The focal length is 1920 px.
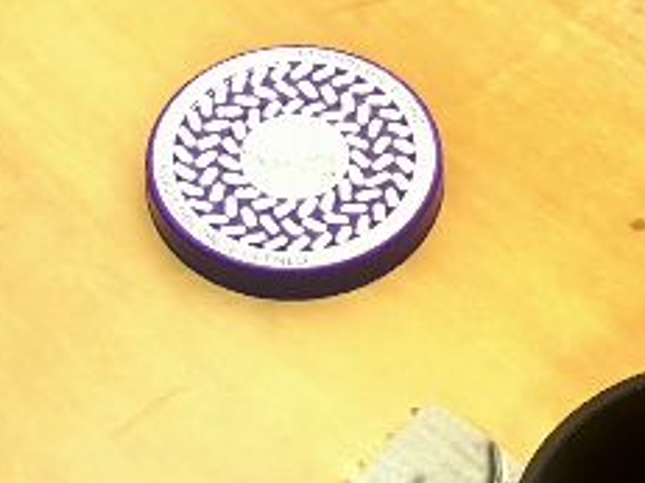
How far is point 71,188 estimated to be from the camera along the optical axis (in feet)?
1.421

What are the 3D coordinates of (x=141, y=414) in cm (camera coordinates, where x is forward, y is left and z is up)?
(39.7, 3.7, -3.5)

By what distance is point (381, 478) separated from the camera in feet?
1.268

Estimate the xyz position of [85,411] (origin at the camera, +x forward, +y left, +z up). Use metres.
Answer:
(0.398, 0.048, -0.035)

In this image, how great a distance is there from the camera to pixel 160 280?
1.369ft

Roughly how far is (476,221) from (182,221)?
0.065 m

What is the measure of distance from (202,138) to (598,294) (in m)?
0.094

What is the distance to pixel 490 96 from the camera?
17.54 inches

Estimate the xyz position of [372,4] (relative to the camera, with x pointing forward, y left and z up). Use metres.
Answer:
(0.464, -0.012, 0.057)

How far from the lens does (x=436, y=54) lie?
0.454 metres

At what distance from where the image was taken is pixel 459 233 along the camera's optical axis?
422mm

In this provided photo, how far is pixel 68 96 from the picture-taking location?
0.449m

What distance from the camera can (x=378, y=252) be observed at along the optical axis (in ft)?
1.342

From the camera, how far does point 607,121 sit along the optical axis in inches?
17.33
